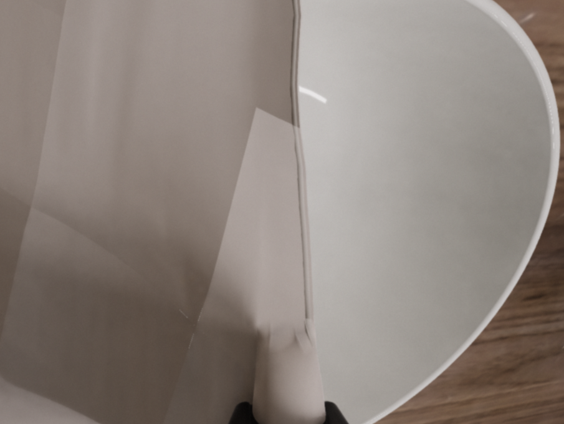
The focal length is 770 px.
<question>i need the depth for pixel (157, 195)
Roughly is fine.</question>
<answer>Roughly 0.11 m.</answer>
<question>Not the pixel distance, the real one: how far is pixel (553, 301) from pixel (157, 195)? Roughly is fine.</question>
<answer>Roughly 0.28 m in a straight line.</answer>
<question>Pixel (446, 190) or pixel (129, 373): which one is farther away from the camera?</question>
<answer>The more distant is pixel (446, 190).</answer>
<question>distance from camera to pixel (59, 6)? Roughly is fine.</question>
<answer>About 0.11 m from the camera.</answer>
